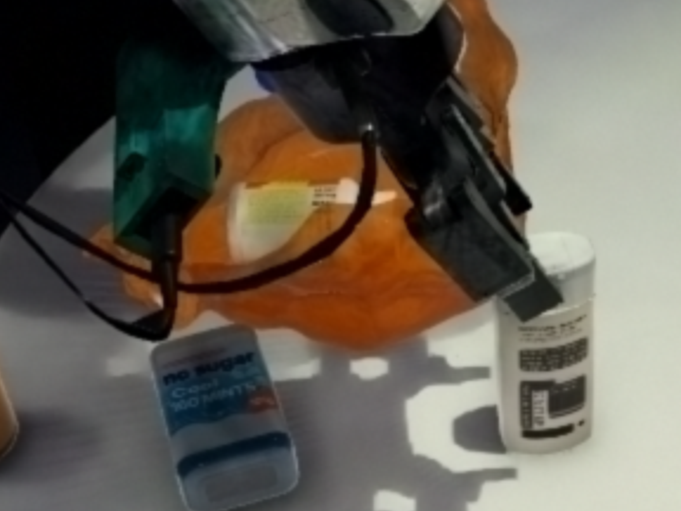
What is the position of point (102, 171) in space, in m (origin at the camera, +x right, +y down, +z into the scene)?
(-0.161, -0.057, 0.909)

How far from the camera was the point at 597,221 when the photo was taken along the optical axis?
81.2 centimetres

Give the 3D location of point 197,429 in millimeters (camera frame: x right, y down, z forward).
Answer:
(-70, 85, 658)

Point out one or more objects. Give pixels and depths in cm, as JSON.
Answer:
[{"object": "mint container", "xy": [216, 431], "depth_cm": 65.5}, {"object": "shampoo bottle", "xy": [549, 363], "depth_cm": 63.4}]

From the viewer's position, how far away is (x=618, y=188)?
0.834m

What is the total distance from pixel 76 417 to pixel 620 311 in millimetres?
304

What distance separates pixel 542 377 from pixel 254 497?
0.152 metres

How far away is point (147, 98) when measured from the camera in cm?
52.7

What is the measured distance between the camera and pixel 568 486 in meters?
0.660

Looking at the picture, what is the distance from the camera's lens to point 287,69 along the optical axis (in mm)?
501

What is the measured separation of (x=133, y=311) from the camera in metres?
0.794

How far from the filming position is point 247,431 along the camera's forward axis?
0.653 meters

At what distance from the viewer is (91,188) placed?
2.939ft
